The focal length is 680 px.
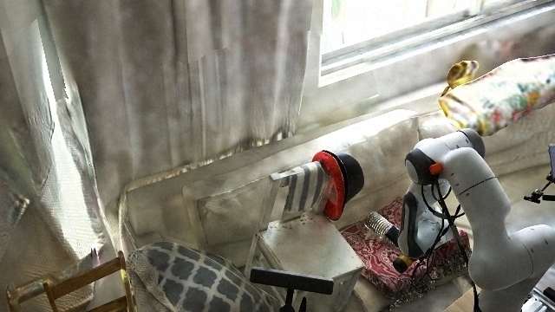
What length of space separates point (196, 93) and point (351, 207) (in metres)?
0.794

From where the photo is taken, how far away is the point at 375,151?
8.480 ft

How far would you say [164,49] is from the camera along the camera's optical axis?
216.4 centimetres

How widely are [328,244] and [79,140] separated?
2.920 feet

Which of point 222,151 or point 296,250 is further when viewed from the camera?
point 222,151

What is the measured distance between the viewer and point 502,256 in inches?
63.20

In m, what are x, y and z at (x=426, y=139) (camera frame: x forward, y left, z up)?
(1.933, -0.422, 0.045)

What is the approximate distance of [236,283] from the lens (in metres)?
2.260

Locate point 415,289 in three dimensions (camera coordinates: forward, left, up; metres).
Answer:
(2.435, -0.494, -0.479)

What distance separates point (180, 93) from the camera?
91.22 inches

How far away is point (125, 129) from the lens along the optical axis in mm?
2286

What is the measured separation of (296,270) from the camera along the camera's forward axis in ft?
7.236

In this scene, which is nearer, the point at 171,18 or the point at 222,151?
the point at 171,18

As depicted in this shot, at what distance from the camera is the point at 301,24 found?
2.362 m

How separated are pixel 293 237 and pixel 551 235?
902 millimetres

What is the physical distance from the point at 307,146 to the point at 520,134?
0.961 meters

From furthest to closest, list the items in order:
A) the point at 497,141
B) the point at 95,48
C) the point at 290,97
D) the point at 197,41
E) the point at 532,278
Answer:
the point at 497,141 > the point at 290,97 > the point at 197,41 > the point at 95,48 > the point at 532,278
